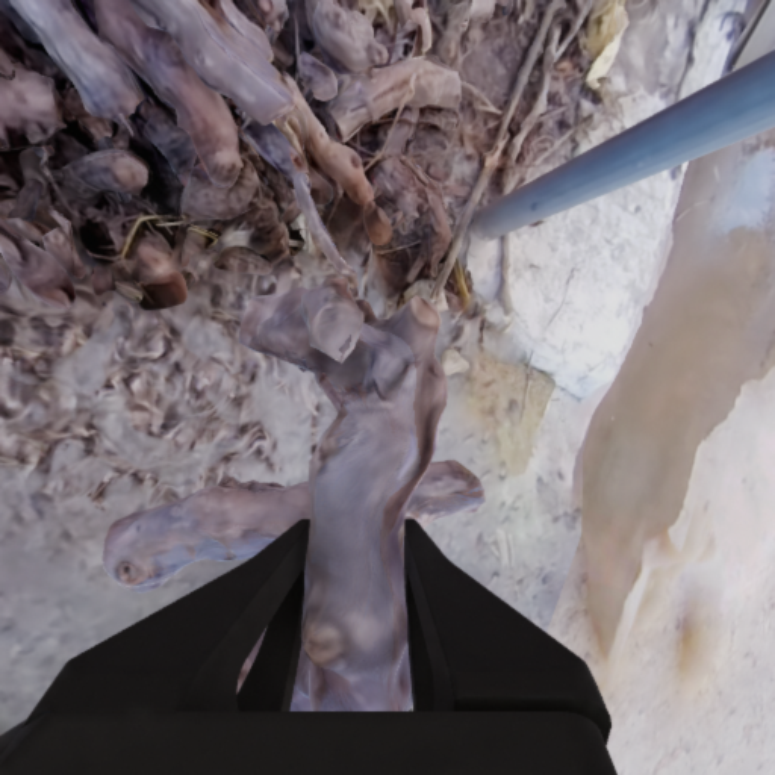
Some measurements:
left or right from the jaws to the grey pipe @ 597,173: right
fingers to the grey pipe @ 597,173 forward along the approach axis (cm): 37
